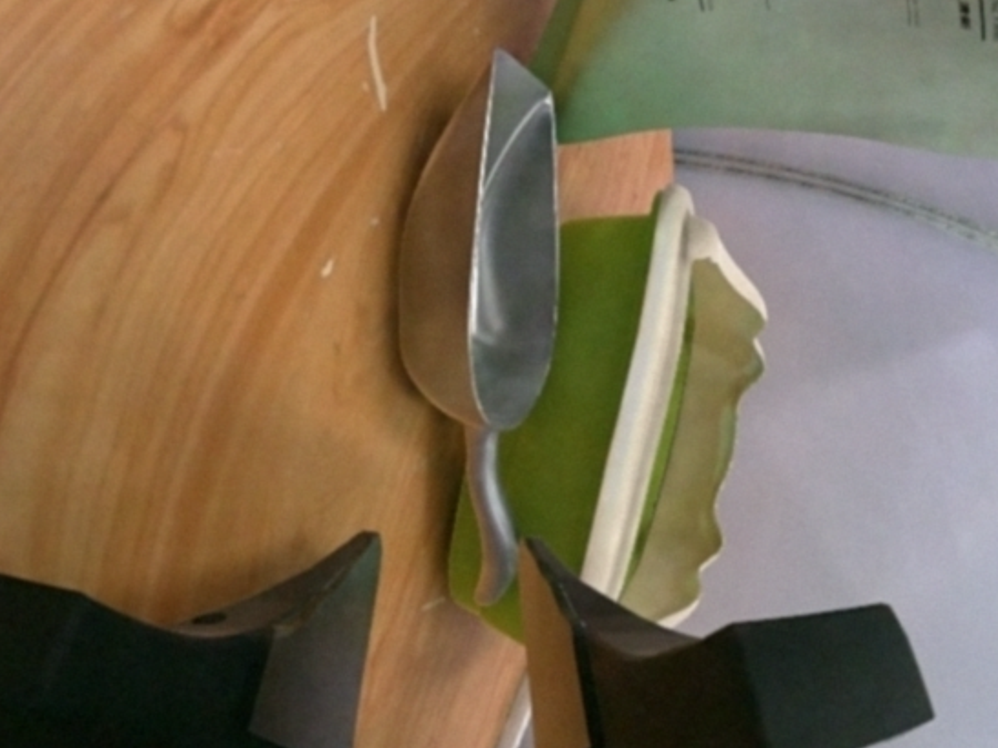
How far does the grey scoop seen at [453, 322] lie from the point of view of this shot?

approx. 5.8 inches

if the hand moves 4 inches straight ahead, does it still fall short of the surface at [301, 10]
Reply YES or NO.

NO

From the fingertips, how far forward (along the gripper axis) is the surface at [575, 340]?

approx. 3.9 inches

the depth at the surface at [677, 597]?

approx. 15.3 inches

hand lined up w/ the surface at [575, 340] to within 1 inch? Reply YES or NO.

NO

